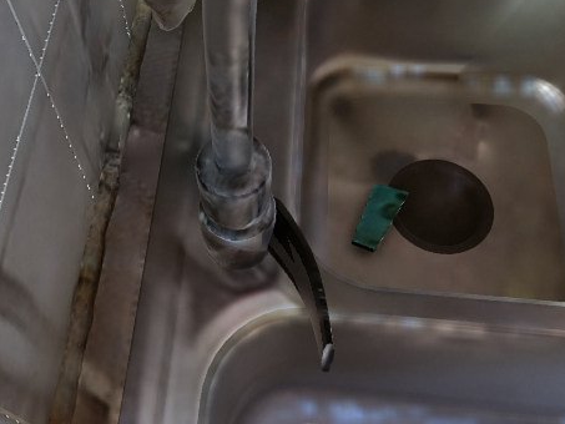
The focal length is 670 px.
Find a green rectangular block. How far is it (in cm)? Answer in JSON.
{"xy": [391, 201], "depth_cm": 63.3}
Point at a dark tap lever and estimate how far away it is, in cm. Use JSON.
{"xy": [293, 247], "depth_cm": 39.1}
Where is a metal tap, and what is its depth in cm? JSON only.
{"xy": [230, 161], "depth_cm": 32.6}
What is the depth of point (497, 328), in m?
0.420
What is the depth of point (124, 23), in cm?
50.5
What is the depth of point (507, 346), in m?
0.440
